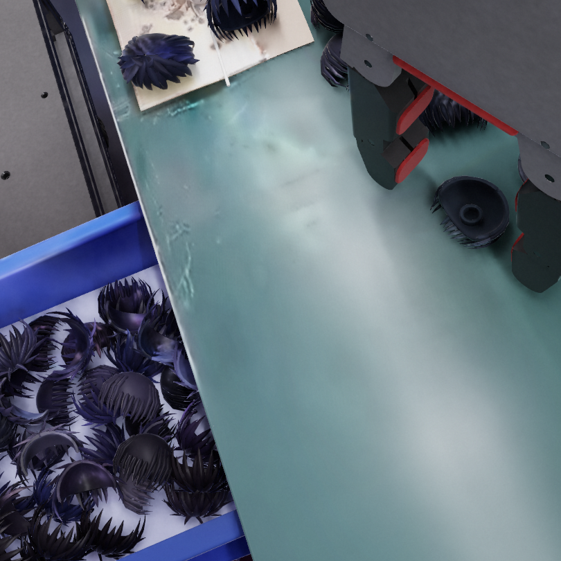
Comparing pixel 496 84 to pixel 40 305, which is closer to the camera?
pixel 496 84

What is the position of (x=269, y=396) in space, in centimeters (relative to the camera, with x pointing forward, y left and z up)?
(59.1, 0.8, -8.3)

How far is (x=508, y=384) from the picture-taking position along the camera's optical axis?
1.849 feet

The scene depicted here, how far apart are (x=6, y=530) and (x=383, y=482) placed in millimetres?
362

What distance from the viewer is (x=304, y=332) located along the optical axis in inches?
23.72

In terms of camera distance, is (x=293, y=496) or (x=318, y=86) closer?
(x=293, y=496)

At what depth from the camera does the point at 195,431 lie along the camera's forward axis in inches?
29.43

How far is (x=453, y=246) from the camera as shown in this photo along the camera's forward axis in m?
0.605

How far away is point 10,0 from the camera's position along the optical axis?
1140 millimetres

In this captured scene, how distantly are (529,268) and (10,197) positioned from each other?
0.703 meters

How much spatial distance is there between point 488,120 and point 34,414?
0.524m

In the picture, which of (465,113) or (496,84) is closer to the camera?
(496,84)

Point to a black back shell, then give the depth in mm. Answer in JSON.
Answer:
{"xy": [481, 199], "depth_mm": 608}

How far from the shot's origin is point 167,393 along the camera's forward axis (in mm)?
750

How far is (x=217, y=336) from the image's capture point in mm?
614

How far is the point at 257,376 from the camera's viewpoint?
0.598 meters

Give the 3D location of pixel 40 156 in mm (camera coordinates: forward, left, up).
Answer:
(1039, 304, 157)

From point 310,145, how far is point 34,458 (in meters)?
0.376
